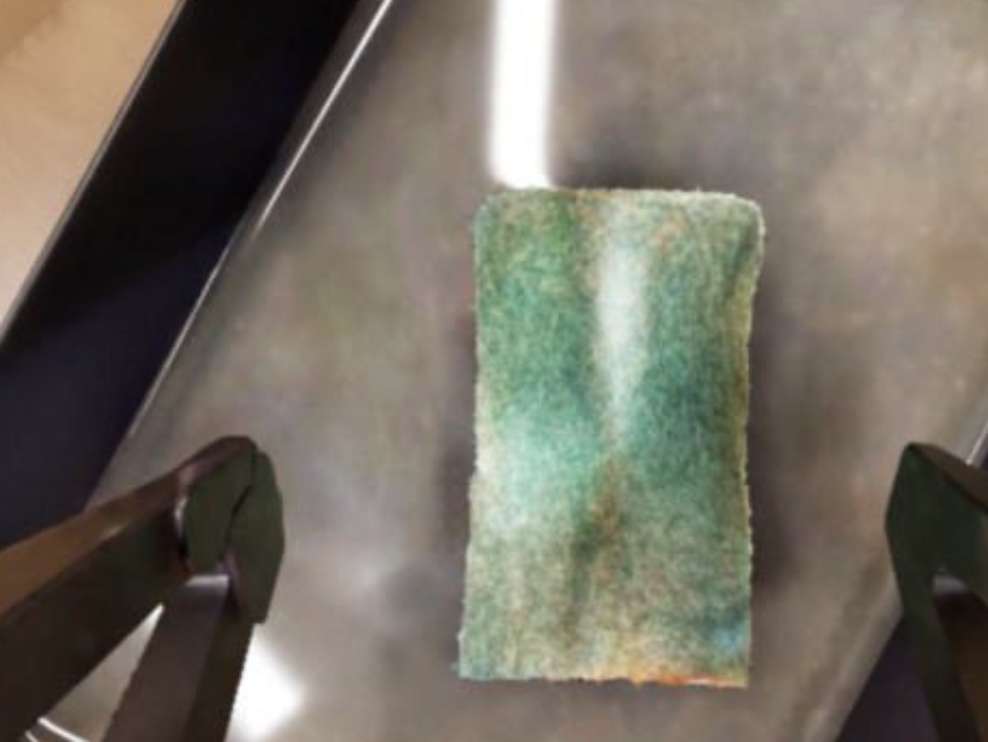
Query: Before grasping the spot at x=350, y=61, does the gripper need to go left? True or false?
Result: true
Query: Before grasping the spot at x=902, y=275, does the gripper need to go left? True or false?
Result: false
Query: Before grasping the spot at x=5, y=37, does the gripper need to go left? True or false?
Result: true
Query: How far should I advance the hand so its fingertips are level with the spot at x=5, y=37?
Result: 105 mm
